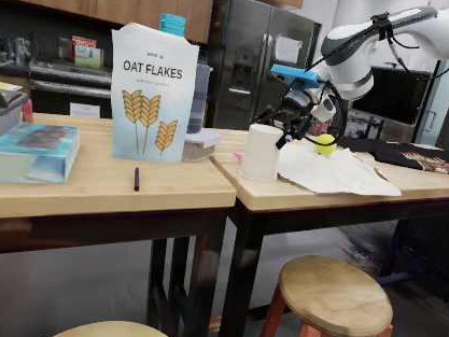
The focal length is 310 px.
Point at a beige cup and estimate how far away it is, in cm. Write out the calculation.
Position in the image: (260, 166)
Edge pixels: (256, 180), (269, 126)
Size in the image = sqrt((269 - 256)**2 + (180 - 126)**2) = 56 px
Real size ~ 13.6 cm
Depth = focal length * real size / size in the image = 310 * 13.6 / 56 = 75.3 cm
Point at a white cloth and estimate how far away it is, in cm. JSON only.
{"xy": [324, 179], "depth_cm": 84.2}
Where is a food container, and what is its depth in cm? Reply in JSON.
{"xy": [190, 153], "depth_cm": 77.7}
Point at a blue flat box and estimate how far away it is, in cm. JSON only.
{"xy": [5, 162], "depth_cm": 50.1}
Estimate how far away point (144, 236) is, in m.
0.621
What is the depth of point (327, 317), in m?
0.788
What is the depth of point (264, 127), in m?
0.757
